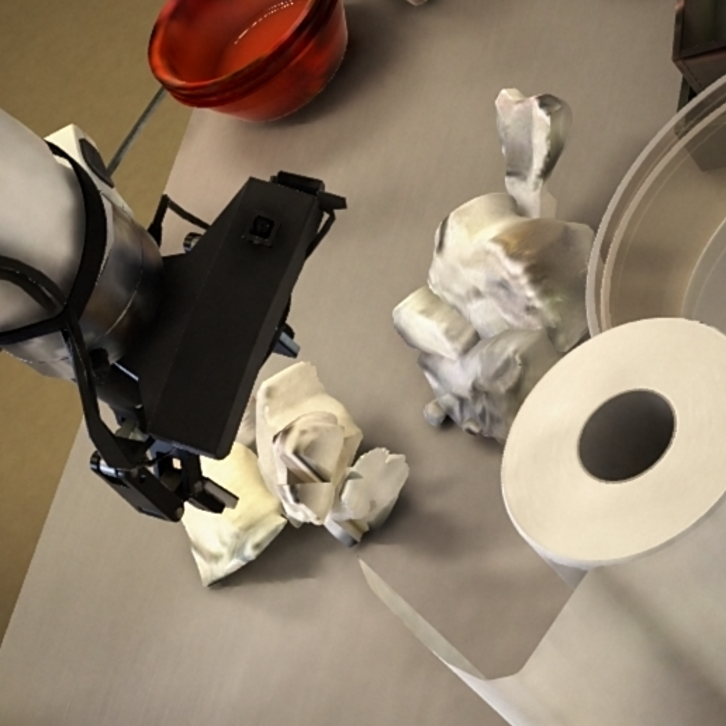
1. the surface at [411, 59] vs the surface at [421, 476], which is further away
Answer in a sentence.
The farther one is the surface at [411, 59].
2. the surface at [279, 155] vs the surface at [711, 37], which is further away
Answer in a sentence.
The farther one is the surface at [279, 155].
3. the surface at [275, 187] vs the surface at [111, 705], which is further away
Answer in a sentence.
The farther one is the surface at [111, 705].
4. the camera and the surface at [469, 452] more than 0.95 m apart? Answer yes or no.
yes
